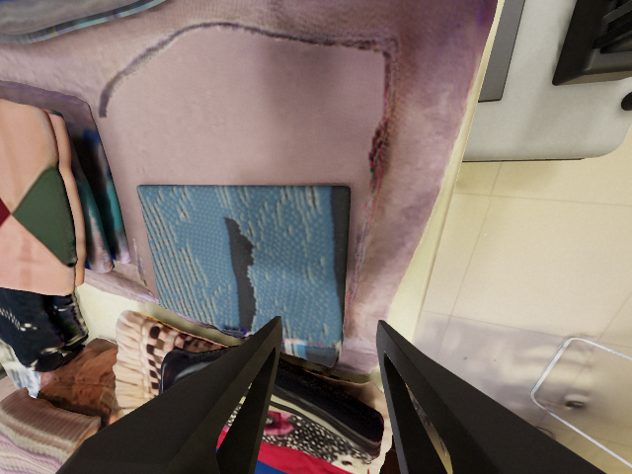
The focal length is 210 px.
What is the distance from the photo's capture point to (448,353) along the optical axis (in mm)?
1026

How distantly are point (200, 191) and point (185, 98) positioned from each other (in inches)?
2.76

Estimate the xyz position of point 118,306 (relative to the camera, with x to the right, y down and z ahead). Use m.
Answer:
(-0.275, 0.097, 0.293)

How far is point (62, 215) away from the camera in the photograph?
17.0 cm

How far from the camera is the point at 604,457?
1.015m

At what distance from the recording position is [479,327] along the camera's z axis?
0.942 m

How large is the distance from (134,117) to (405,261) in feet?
0.830

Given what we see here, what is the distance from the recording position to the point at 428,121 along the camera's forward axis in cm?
12.9

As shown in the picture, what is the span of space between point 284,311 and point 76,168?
0.703 feet

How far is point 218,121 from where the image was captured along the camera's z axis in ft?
0.530

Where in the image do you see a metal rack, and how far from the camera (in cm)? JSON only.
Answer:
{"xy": [570, 340], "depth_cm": 85.1}

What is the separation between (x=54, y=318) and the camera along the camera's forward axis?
0.297m

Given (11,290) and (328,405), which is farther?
(11,290)

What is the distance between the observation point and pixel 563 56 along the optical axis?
1.491 feet

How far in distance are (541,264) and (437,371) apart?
1097 mm

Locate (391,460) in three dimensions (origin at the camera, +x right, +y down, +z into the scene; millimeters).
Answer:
(363, 1075, 1014)

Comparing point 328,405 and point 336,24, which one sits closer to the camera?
point 336,24

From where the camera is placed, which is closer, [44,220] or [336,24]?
[336,24]
